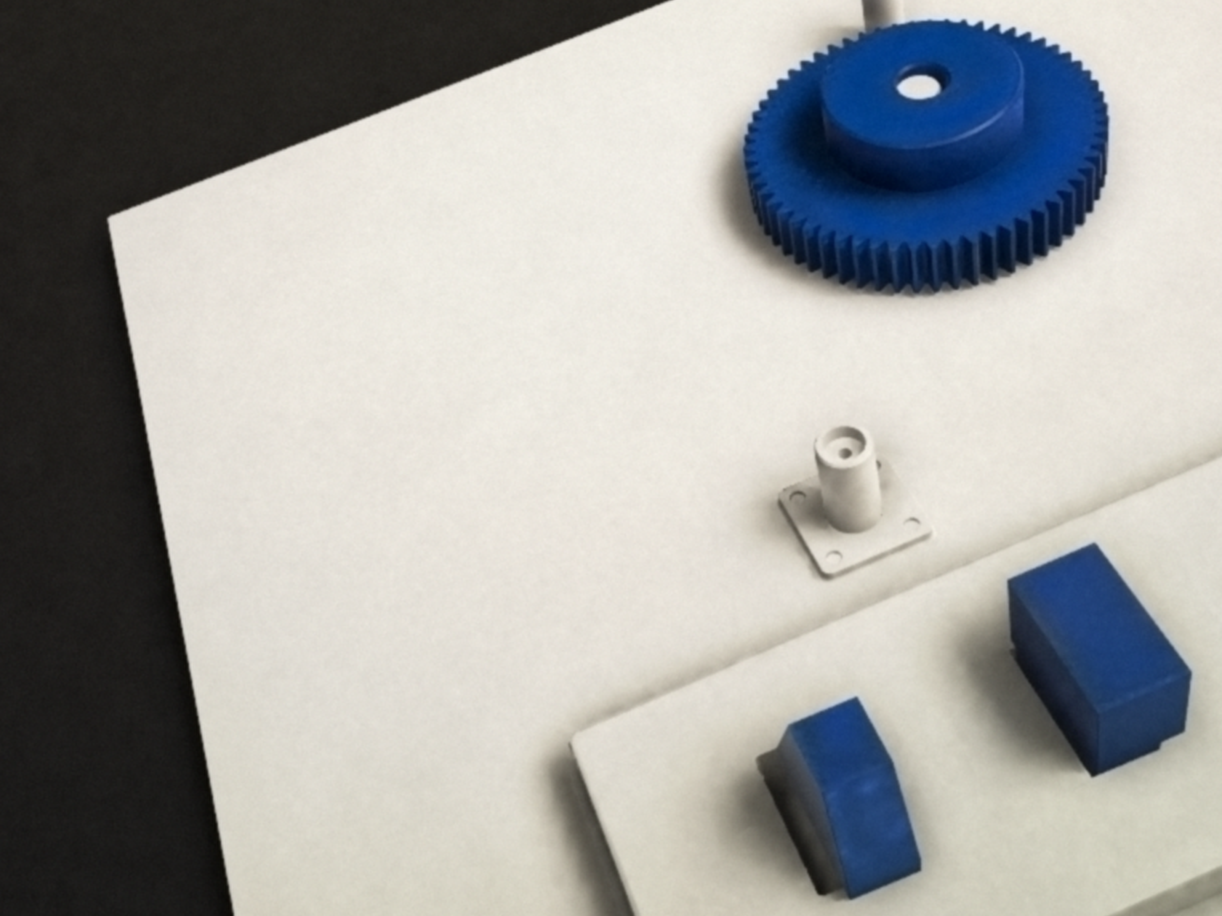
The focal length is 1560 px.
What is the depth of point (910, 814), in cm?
18.8
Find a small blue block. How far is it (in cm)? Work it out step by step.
Location: (822, 771)
Edges: (812, 714), (895, 880)
Apparent span = √((895 − 812)² + (880 − 714)²) = 186 px
Real span ≈ 2.2 cm
Distance from the camera = focal length × real span ÷ apparent span = 1560 × 2.2 ÷ 186 = 18.5 cm
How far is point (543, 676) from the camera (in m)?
0.222
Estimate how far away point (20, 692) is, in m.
0.248
